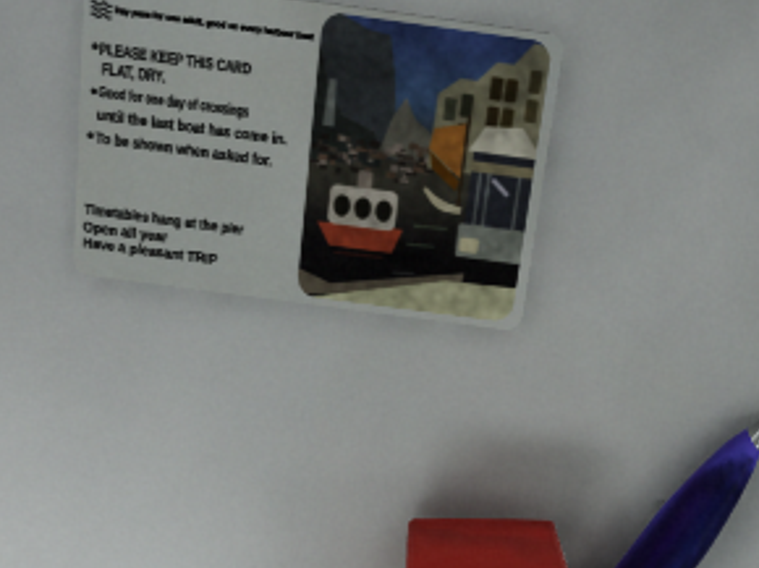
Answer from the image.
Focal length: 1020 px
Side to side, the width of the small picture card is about 5.4 centimetres.
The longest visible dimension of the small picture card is 8.5 centimetres.
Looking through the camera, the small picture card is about 18.9 centimetres away.
